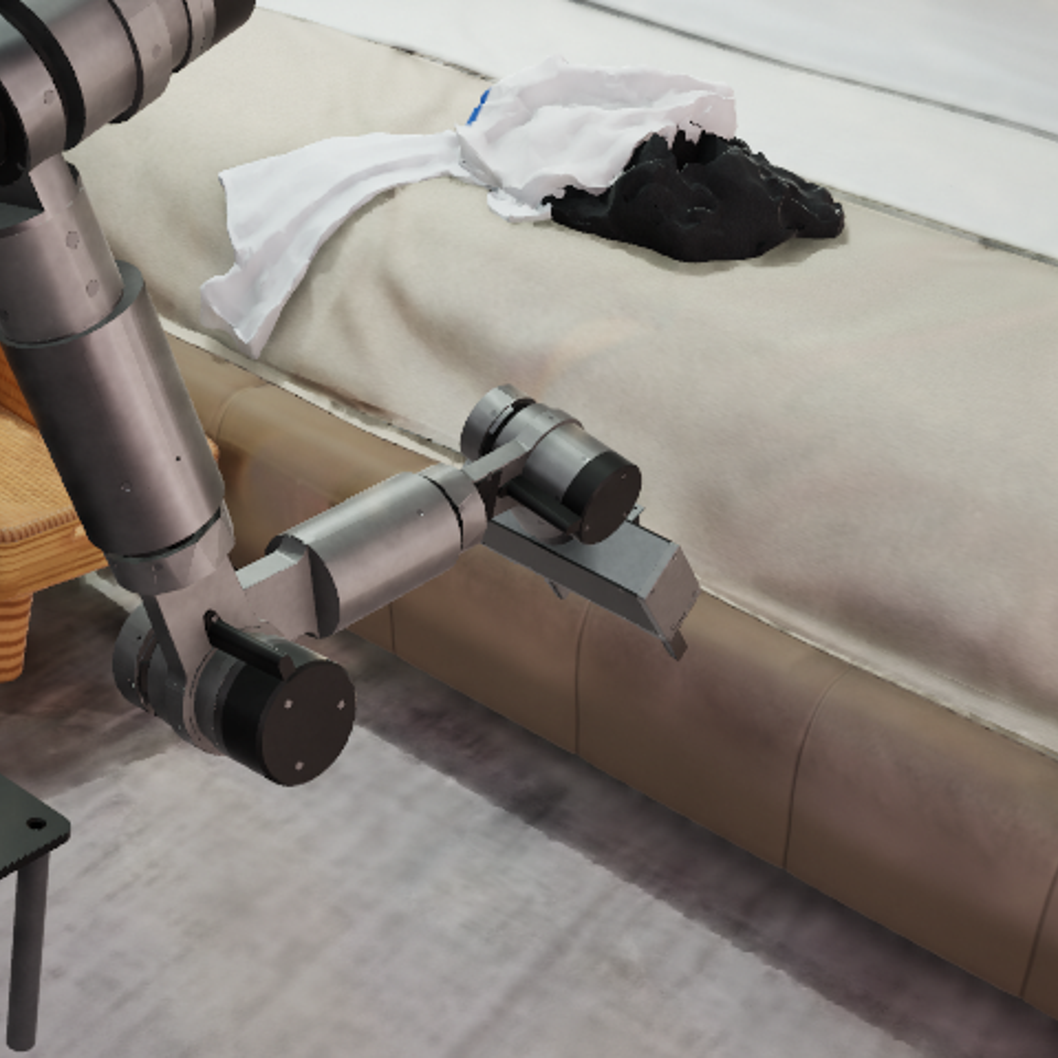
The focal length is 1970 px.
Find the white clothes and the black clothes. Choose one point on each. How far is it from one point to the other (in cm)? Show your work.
White clothes: pixel (556, 106), depth ≈ 204.1 cm
Black clothes: pixel (684, 181), depth ≈ 195.0 cm
Difference across the image ≈ 14.9 cm
Depth difference = 204.1 - 195.0 = 9.1 cm
Distance = sqrt(difference across the image^2 + depth difference^2) = sqrt(14.9^2 + 9.1^2) = 17.5 cm
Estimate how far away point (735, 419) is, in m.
1.802
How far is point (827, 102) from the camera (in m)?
2.435
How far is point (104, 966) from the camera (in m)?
1.634
